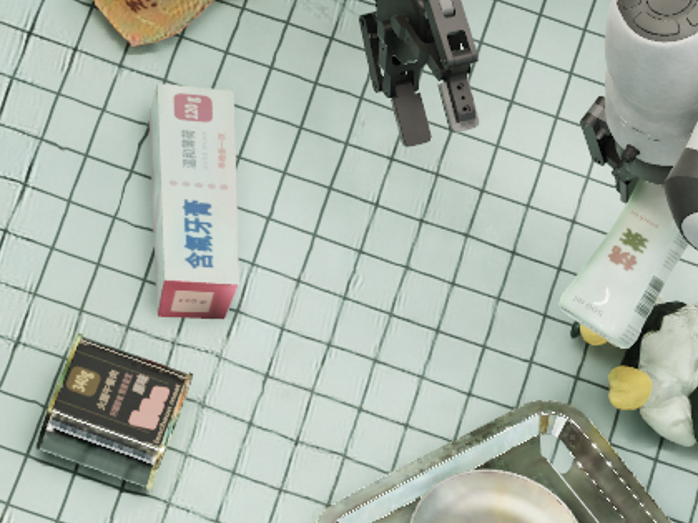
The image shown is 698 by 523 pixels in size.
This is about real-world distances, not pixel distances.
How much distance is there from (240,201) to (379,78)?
0.16 meters

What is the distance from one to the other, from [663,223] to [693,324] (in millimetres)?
120

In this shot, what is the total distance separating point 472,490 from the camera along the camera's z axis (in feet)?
13.20

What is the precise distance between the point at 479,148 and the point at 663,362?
0.852 ft

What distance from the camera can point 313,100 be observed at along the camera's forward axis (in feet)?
13.80

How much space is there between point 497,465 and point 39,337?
1.154ft

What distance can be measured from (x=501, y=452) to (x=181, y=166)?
322mm

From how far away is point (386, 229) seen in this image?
13.624ft

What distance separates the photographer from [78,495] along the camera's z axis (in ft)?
13.01

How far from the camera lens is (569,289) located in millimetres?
4002

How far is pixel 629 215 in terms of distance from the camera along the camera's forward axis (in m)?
4.00

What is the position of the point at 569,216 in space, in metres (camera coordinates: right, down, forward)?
(0.168, -0.034, 4.190)

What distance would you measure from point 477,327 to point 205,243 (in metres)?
0.22

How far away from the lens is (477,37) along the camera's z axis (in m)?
4.27

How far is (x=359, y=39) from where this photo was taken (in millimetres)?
4249

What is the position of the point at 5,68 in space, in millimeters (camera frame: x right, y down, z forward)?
(-262, -147, 4165)

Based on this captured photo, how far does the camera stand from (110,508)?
3.96 meters

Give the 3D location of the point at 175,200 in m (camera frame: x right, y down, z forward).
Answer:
(-0.129, -0.046, 4.078)
